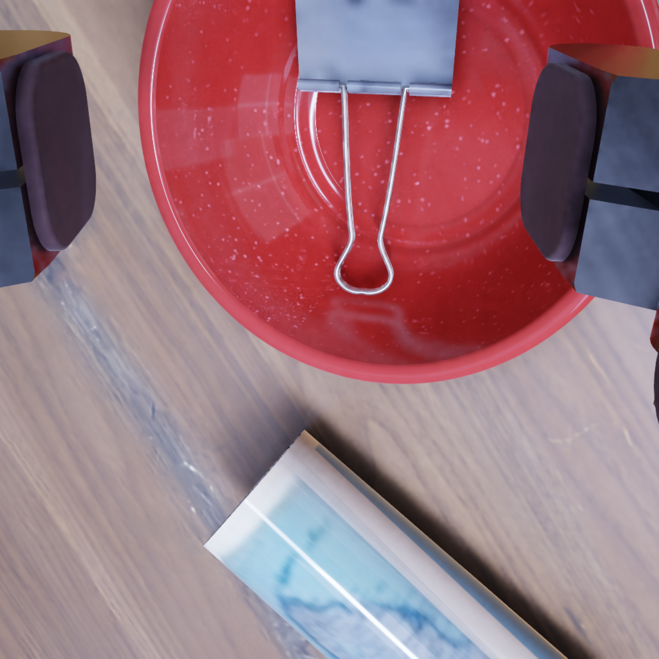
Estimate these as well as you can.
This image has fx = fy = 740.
spatial distance the rolled map near (296, 548) to the clip near (419, 38) = 18.1cm
farther of the rolled map near (296, 548) and the clip near (419, 38) = the rolled map
the surface at (485, 169) distance from lens = 26.1cm
the surface at (327, 636) depth value = 27.5cm
depth of the surface at (6, 359) = 37.6cm
the surface at (73, 2) z-depth = 29.8cm
the surface at (289, 578) depth (from camera) = 27.2cm
the surface at (163, 157) depth from viewpoint = 24.7cm
